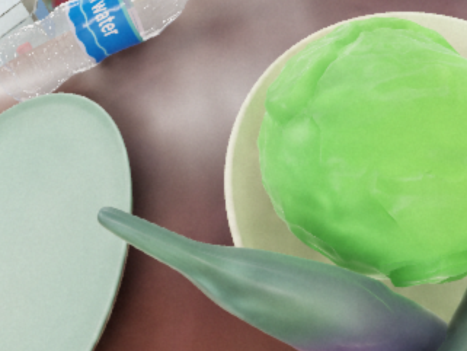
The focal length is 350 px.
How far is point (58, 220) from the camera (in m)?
0.207
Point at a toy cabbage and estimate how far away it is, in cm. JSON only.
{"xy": [346, 114], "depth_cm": 8.1}
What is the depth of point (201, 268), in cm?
6.9
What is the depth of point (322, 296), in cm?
6.6
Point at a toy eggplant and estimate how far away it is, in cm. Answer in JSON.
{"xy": [322, 302], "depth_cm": 6.6}
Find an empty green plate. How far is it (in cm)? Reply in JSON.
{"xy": [53, 281], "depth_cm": 18.8}
